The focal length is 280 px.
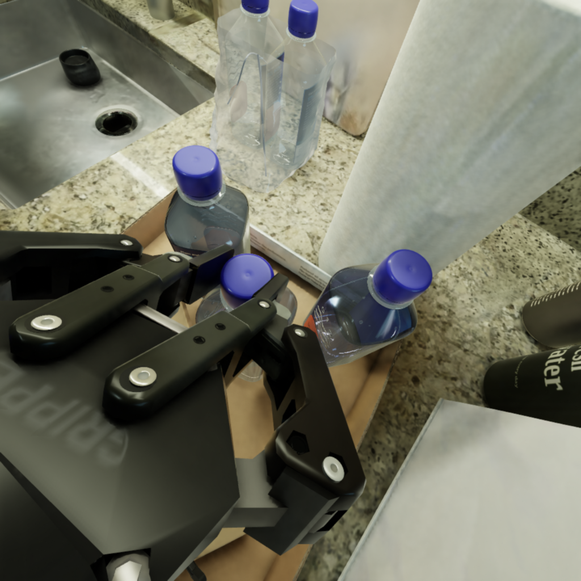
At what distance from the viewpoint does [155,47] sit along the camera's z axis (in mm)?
541

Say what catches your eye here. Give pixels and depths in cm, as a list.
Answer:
- black stopper (89, 75): 63.2 cm

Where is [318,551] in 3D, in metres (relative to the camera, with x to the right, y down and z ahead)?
(0.025, 0.234, 0.248)

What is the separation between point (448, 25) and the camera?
124 millimetres

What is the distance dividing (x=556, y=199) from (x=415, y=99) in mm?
407

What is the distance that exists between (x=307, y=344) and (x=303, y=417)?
1.23 inches

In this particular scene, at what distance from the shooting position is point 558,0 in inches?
3.86

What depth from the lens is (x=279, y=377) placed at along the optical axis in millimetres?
106

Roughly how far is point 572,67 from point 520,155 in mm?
38

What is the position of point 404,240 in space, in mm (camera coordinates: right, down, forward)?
(90, -39, 218)

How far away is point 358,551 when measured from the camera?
213mm

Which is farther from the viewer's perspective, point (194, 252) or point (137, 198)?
point (137, 198)

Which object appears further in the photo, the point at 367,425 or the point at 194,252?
the point at 367,425

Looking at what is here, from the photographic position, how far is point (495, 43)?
0.373 feet

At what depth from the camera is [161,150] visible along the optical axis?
1.355ft

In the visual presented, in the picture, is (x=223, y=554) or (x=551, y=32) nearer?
(x=551, y=32)

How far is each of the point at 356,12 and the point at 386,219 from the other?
13.94 inches

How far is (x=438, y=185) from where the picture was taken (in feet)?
0.555
